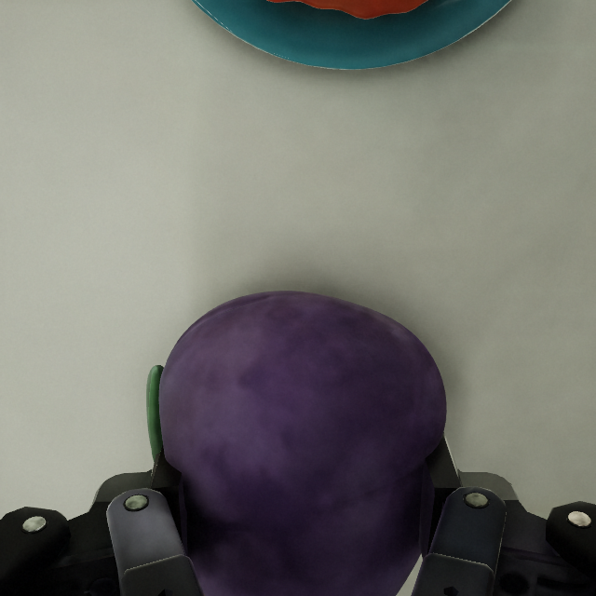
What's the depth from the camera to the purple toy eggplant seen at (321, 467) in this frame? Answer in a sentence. The purple toy eggplant seen at (321, 467) sits about 143 mm away.
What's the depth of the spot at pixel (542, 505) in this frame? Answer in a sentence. The spot at pixel (542, 505) sits about 222 mm away.
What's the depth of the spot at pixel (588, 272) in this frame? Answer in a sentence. The spot at pixel (588, 272) sits about 194 mm away.
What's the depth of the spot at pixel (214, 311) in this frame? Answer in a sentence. The spot at pixel (214, 311) sits about 159 mm away.
